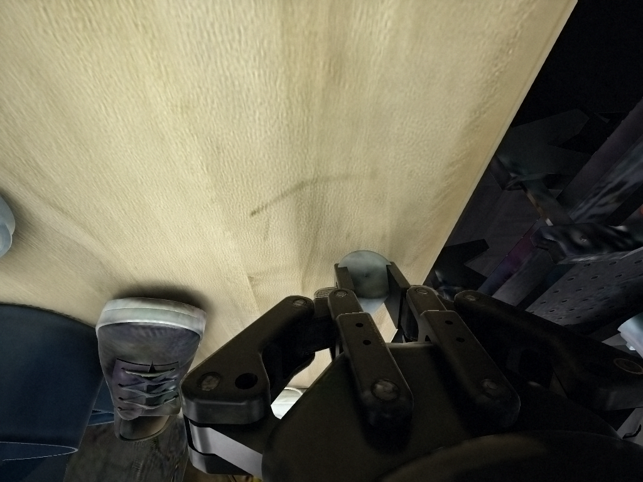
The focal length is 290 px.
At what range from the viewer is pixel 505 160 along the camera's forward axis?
0.265m

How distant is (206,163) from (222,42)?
5.7 centimetres

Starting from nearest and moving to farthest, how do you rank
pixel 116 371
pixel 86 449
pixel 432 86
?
pixel 432 86 < pixel 116 371 < pixel 86 449

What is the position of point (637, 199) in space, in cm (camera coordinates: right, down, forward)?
(23.4, -3.0, 21.8)

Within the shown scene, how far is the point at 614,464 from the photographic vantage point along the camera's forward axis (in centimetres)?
3.4

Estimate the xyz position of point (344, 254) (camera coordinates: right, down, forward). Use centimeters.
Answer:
(1.7, 1.0, 22.0)

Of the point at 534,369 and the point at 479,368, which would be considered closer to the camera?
the point at 479,368

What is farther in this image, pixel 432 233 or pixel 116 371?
pixel 116 371

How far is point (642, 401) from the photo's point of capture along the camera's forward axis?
79 mm

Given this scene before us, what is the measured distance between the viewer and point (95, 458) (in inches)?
20.32

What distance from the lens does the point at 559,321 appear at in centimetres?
38.3

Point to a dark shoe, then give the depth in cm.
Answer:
[131, 351], 23.2 cm

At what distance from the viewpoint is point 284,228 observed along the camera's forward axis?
0.634ft

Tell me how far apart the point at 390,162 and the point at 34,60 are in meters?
0.155

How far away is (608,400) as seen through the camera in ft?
0.255

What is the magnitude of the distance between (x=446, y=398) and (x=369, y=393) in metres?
0.023

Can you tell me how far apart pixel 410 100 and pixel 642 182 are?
0.209 metres

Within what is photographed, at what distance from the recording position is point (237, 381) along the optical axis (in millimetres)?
80
